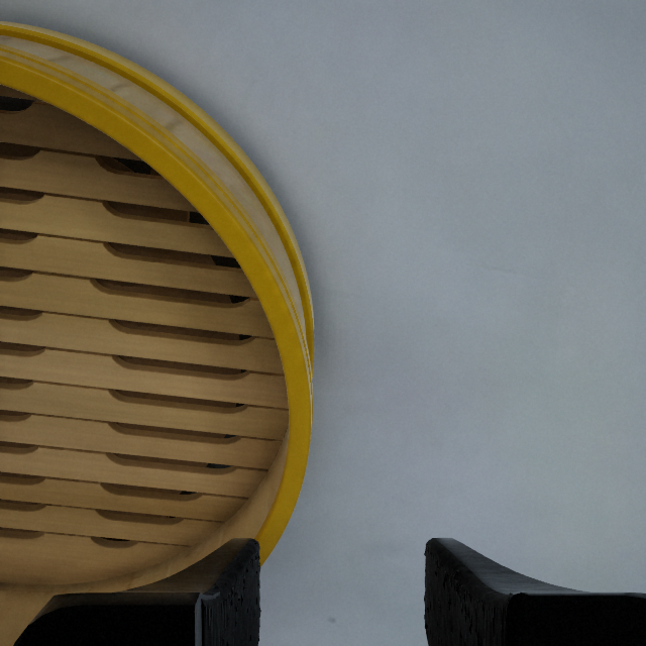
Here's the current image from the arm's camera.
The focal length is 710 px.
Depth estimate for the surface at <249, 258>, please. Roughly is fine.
The camera is 19 cm from the surface at <249, 258>.
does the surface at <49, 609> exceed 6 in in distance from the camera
no
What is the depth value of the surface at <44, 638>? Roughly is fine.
Roughly 9 cm.
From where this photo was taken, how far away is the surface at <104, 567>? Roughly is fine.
Looks like 28 cm.
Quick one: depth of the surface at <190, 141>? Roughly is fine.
About 20 cm from the camera.
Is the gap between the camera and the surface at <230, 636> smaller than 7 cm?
no
